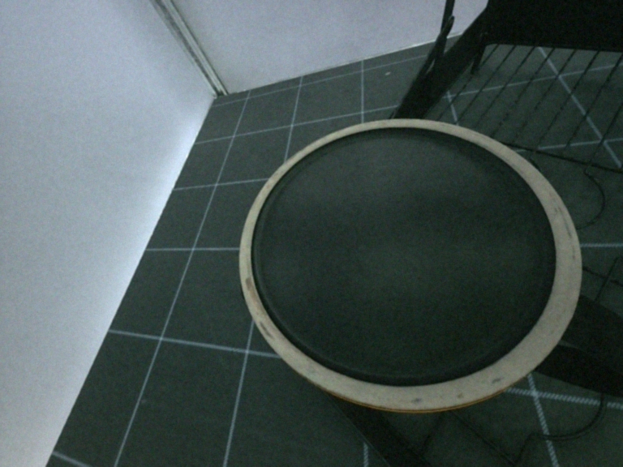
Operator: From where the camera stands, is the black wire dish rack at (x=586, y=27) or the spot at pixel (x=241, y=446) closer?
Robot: the spot at pixel (x=241, y=446)
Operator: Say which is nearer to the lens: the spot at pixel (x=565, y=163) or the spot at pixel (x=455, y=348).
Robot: the spot at pixel (x=455, y=348)
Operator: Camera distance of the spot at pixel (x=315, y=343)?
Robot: about 2.5 inches
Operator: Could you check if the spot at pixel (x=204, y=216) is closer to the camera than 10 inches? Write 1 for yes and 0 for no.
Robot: 0
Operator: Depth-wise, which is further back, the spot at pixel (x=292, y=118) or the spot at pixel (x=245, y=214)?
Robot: the spot at pixel (x=292, y=118)
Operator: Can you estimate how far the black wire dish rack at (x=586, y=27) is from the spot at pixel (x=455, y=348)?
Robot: about 14.4 inches
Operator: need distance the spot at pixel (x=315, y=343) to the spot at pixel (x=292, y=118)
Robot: about 14.1 inches
